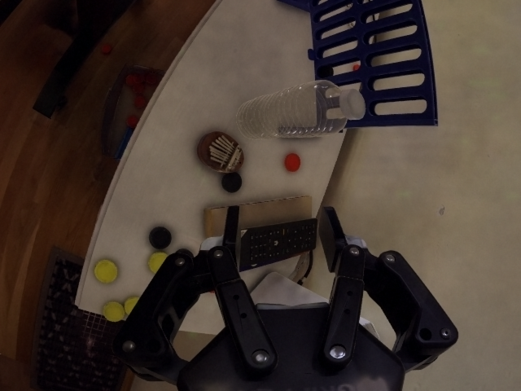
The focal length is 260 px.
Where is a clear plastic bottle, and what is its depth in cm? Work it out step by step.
Location: (277, 108)
Edge pixels: (285, 88), (295, 137)
Apparent size = √((295 - 285)² + (137 - 88)²) = 50 px
Real size ≈ 5.9 cm
Distance from the camera = focal length × real size / apparent size = 260 × 5.9 / 50 = 30.7 cm
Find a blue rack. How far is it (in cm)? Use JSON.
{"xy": [348, 57], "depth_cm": 32.9}
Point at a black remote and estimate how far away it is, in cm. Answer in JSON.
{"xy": [286, 244], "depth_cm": 39.8}
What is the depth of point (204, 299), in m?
0.391
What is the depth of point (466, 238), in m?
0.300
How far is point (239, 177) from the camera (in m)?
0.389
